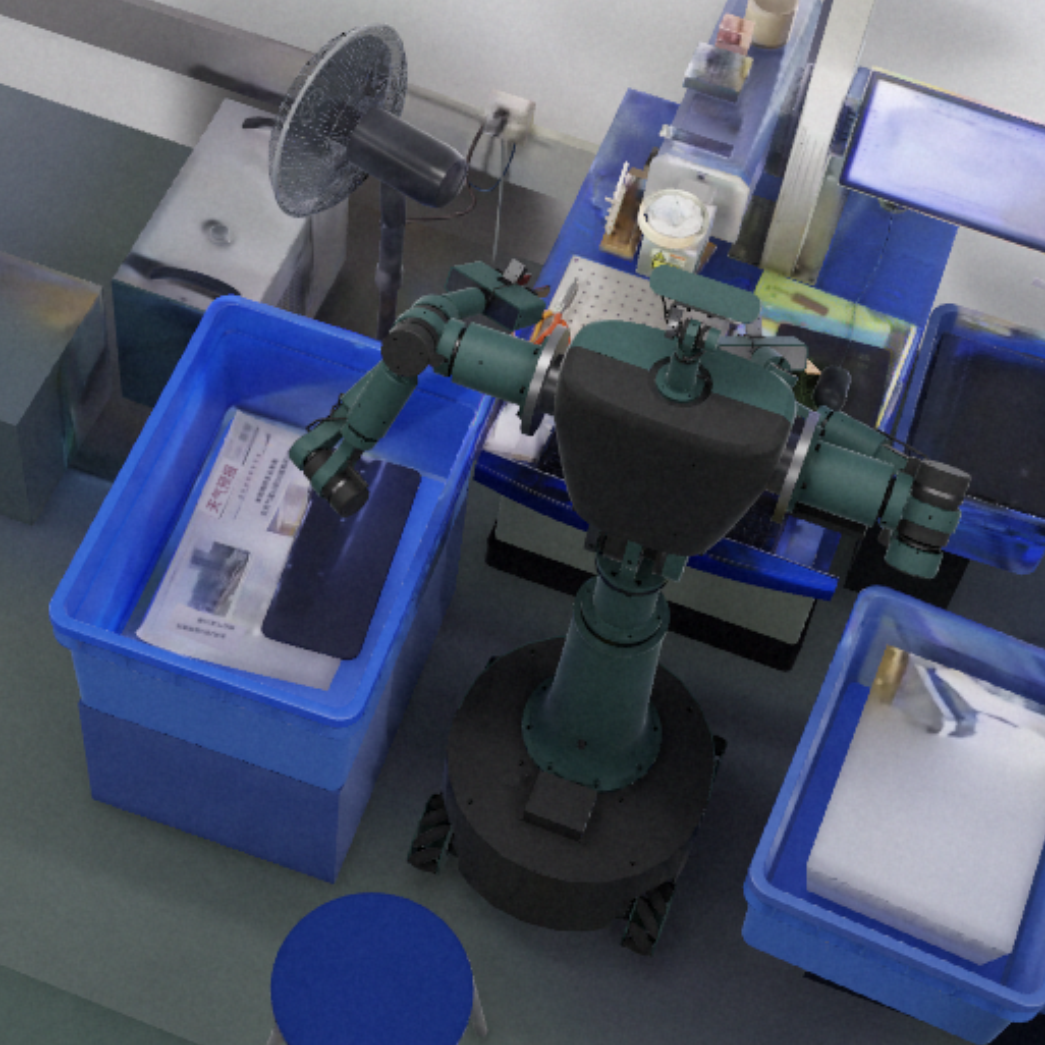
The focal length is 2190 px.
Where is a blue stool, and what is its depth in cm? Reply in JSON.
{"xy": [402, 1017], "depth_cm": 341.7}
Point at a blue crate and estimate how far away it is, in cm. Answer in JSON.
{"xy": [102, 618], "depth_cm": 374.6}
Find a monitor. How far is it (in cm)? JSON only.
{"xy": [929, 151], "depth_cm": 364.7}
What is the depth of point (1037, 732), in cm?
364.7
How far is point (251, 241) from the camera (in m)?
4.334
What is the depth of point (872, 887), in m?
3.475
